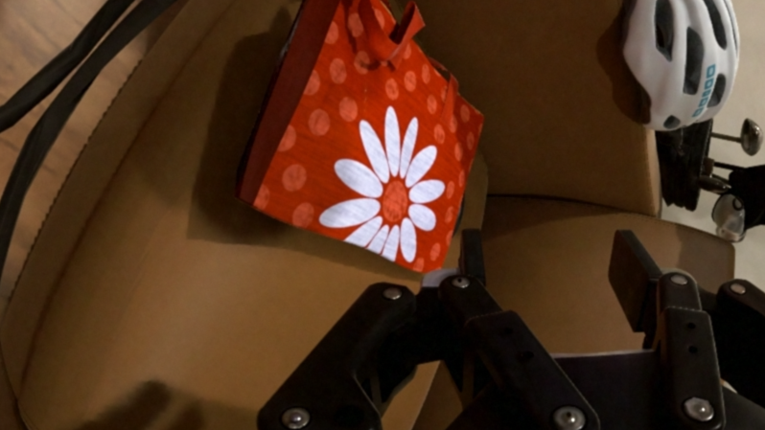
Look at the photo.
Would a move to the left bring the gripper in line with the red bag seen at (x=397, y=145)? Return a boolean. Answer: True
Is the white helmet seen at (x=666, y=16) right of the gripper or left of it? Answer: Right.
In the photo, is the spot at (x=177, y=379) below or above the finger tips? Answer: Below.
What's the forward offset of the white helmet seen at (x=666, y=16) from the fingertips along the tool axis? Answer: 26.1 cm.
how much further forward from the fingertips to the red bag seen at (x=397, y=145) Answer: 24.0 cm.
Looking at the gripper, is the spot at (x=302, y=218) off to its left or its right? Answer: Left.
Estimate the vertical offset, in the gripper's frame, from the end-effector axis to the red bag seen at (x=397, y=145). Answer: 1.7 cm down.
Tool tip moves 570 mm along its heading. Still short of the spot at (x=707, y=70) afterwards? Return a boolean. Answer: False
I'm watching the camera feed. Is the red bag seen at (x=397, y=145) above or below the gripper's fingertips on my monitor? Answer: Above.
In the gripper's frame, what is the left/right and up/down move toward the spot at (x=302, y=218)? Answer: 14.7 cm left; 5.0 cm down.
